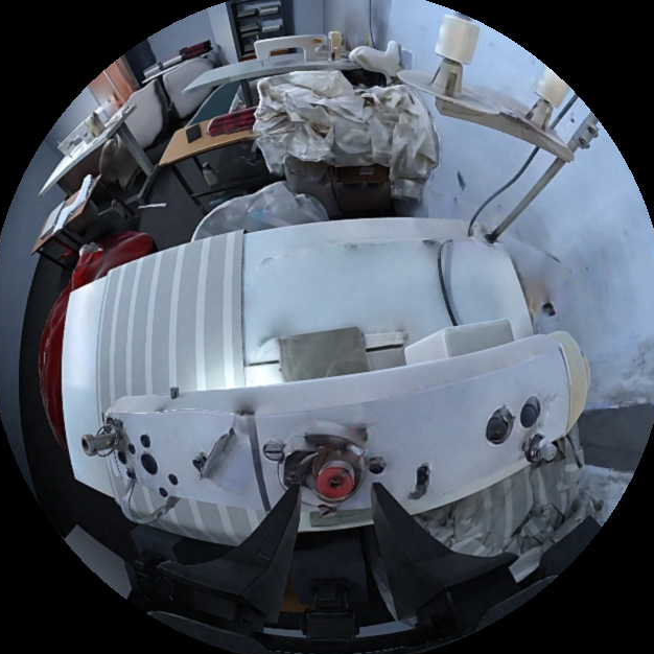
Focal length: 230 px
### Do you think the white sewing machine at 446,423 or the spot at pixel 125,320 is closer to the camera?
white sewing machine at 446,423

### How far back from the lens is the thread stand at 469,102 (inches)?
4.2

### From this vantage point, how far off is the spot at pixel 487,500 (inches)?
14.3

### depth of the spot at pixel 111,363
[inches]
13.6

### Taking 9.7 inches as the threshold, is the spot at pixel 218,446 beyond it from the camera? Answer yes or no.
No

### Tell which is farther away: the spot at pixel 383,506 or the spot at pixel 327,426.
spot at pixel 327,426

### depth of the spot at pixel 473,398
[inches]
5.3

